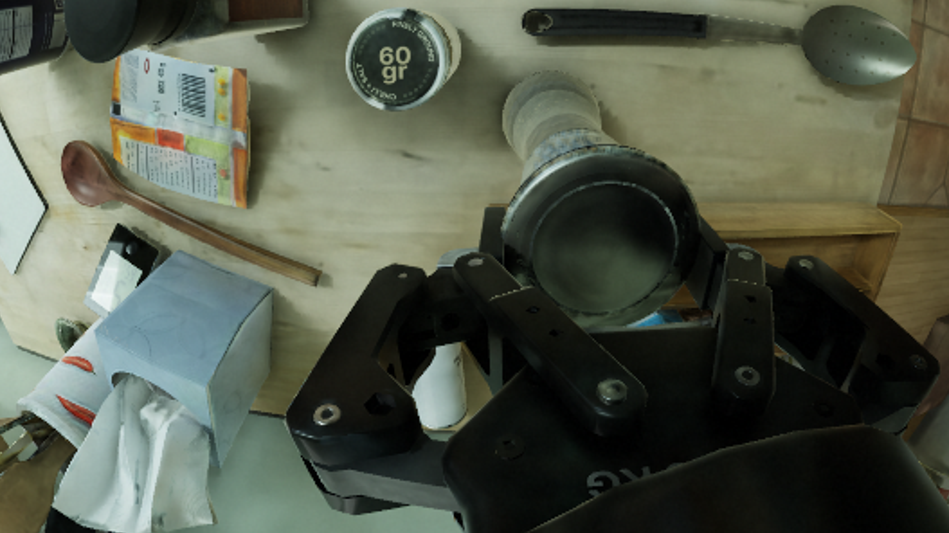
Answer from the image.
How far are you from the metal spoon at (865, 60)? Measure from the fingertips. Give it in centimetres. 30.3 centimetres
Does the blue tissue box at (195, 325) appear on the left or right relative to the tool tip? Left
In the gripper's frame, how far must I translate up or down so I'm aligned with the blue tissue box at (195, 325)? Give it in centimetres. Down 12.4 centimetres
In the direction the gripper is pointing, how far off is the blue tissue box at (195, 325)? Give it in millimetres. 80 millimetres
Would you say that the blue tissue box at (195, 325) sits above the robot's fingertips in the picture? No
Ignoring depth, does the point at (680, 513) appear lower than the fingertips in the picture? Yes
